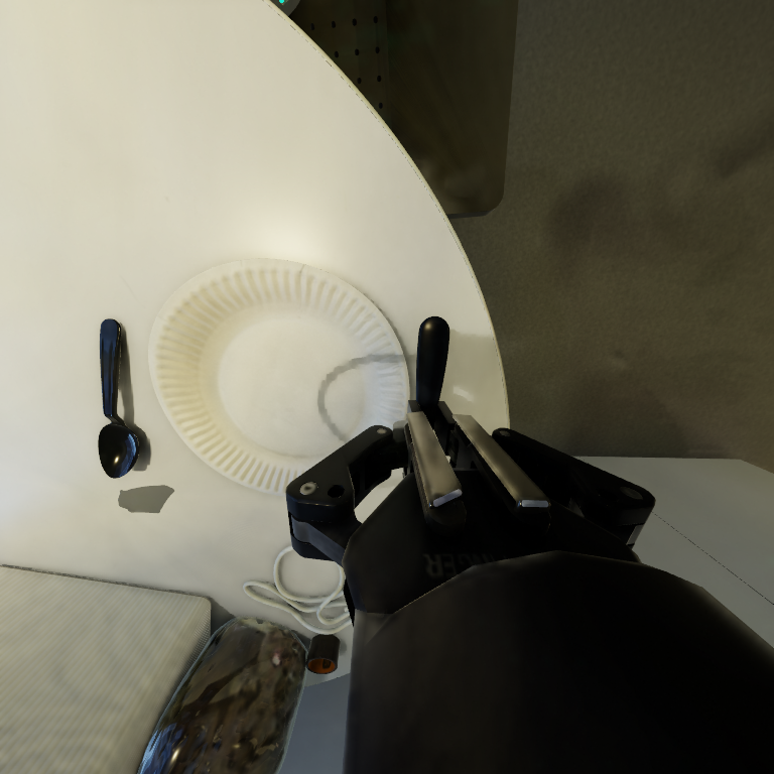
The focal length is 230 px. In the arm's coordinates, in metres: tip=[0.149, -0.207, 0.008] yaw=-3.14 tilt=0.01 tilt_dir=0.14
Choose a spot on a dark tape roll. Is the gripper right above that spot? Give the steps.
Dark tape roll: at (324, 648)
Where the gripper would land: (415, 388)
Error right in the picture: about -0.107 m
Error up in the picture: about -0.398 m
Picture right, in the arm's axes = (cos(yaw), sin(yaw)) = (cos(-3.14), sin(-3.14)) = (-1.000, -0.002)
Picture up, in the arm's axes = (-sin(yaw), cos(yaw)) = (0.002, -1.000)
Move = error right * picture right + error up * picture up = -0.107 * (-1.000, -0.002) + (-0.398) * (0.002, -1.000) = (0.106, 0.398) m
New position = tip + move = (0.149, -0.207) + (0.106, 0.398) = (0.255, 0.191) m
Distance to move = sqrt(0.106^2 + 0.398^2) = 0.412 m
Lined up (within 0.02 m)? 0.412 >= 0.02, so no
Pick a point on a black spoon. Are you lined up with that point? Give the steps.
Black spoon: at (118, 464)
Where the gripper would land: (415, 388)
Error right in the picture: about -0.301 m
Error up in the picture: about -0.088 m
Picture right, in the arm's axes = (cos(yaw), sin(yaw)) = (cos(-3.14), sin(-3.14)) = (-1.000, -0.002)
Picture up, in the arm's axes = (-sin(yaw), cos(yaw)) = (0.002, -1.000)
Move = error right * picture right + error up * picture up = -0.301 * (-1.000, -0.002) + (-0.088) * (0.002, -1.000) = (0.301, 0.089) m
New position = tip + move = (0.149, -0.207) + (0.301, 0.089) = (0.450, -0.118) m
Distance to move = sqrt(0.301^2 + 0.089^2) = 0.314 m
Lined up (within 0.02 m)? 0.314 >= 0.02, so no
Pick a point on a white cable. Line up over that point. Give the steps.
White cable: at (278, 591)
Where the gripper would land: (415, 388)
Error right in the picture: about -0.165 m
Error up in the picture: about -0.296 m
Picture right, in the arm's axes = (cos(yaw), sin(yaw)) = (cos(-3.14), sin(-3.14)) = (-1.000, -0.002)
Picture up, in the arm's axes = (-sin(yaw), cos(yaw)) = (0.002, -1.000)
Move = error right * picture right + error up * picture up = -0.165 * (-1.000, -0.002) + (-0.296) * (0.002, -1.000) = (0.164, 0.296) m
New position = tip + move = (0.149, -0.207) + (0.164, 0.296) = (0.313, 0.089) m
Distance to move = sqrt(0.164^2 + 0.296^2) = 0.338 m
Lined up already (within 0.02 m)? 0.338 >= 0.02, so no
